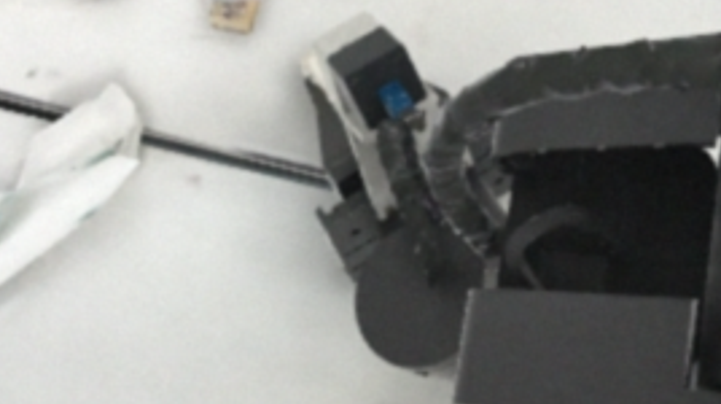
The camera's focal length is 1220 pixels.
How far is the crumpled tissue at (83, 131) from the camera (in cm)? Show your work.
Physical size ≈ 6.0 cm
Edges: (30, 145), (142, 116)
Size in the image = √((142 - 30)² + (145 - 116)²) = 116 px
Depth = focal length · physical size / size in the image = 1220 · 6.0 / 116 = 63.1 cm
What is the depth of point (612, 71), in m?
0.234
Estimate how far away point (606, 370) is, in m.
0.270
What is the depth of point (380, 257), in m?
0.484
